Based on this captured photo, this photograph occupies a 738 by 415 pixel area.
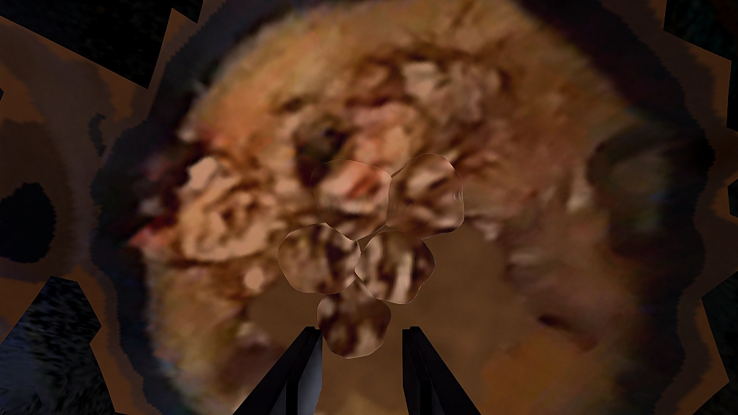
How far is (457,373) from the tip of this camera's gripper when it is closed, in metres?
0.041

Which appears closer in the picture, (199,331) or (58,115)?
(58,115)

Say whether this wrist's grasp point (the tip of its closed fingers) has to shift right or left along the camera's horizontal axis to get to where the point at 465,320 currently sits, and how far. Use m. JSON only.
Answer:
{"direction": "right", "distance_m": 0.042}

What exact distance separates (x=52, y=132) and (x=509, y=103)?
15.0 centimetres

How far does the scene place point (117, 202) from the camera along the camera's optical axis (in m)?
0.104

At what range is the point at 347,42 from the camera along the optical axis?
100 millimetres

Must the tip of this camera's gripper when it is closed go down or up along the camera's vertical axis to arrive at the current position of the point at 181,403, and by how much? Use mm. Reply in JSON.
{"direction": "down", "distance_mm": 19}

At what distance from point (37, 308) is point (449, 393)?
137 millimetres

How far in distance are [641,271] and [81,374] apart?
20.8 cm

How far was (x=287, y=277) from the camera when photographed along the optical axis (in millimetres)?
110

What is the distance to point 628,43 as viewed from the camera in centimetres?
8.9

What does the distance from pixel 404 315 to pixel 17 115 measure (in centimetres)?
14.4

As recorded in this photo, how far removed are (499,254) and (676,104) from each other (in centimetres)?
7.2

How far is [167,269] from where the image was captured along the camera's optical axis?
10.9 centimetres

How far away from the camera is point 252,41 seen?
9.7cm

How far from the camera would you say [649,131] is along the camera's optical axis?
9.5cm

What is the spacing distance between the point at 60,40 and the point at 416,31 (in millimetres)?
108

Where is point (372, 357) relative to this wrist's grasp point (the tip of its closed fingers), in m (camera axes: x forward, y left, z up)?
(0.006, -0.004, -0.003)

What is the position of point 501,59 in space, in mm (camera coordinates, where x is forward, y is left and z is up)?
(98, -45, 50)

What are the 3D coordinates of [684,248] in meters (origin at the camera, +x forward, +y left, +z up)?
(0.100, -0.109, -0.014)

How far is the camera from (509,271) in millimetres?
115

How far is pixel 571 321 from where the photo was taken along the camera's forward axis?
10.8 cm

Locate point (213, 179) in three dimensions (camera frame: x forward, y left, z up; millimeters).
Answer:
(106, 57, 10)
